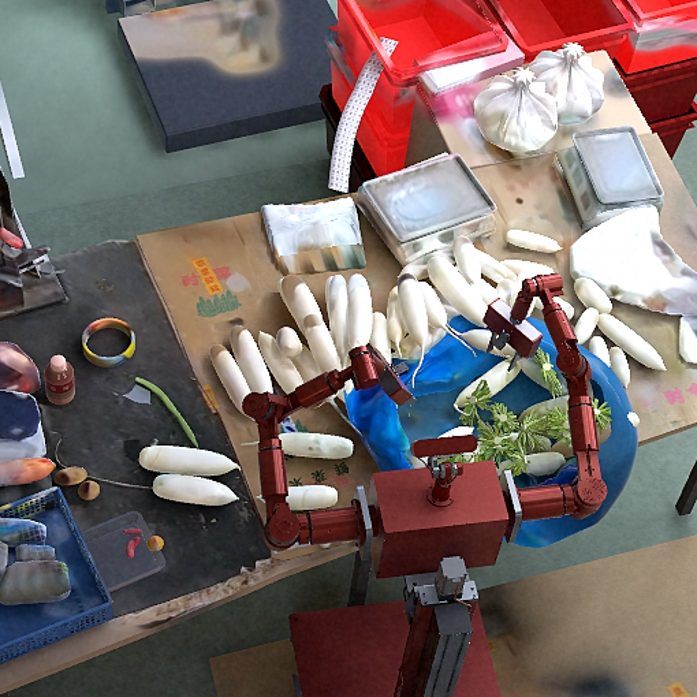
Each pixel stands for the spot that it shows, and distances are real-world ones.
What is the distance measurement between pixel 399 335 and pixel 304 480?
1.580 feet

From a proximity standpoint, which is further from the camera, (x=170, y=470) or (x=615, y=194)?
(x=615, y=194)

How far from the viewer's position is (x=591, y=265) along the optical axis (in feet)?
15.923

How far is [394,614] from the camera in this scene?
192.06 inches

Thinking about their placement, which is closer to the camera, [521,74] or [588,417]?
[588,417]

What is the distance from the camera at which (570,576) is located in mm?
5296

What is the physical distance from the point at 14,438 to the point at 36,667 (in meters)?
0.632

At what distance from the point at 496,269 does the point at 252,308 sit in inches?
28.48

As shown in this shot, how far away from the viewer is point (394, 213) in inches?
192.58

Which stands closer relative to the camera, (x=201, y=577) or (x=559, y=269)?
(x=201, y=577)

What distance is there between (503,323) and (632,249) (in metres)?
0.675

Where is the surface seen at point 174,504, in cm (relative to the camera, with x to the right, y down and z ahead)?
(-45.7, 41.0, 435.3)

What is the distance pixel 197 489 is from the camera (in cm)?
431.1

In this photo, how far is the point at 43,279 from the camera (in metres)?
4.737

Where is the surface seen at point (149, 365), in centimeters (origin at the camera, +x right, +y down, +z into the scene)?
(-55.2, 4.7, 461.1)

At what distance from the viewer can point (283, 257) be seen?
191.28 inches

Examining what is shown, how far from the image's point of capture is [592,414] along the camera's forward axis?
13.461 ft
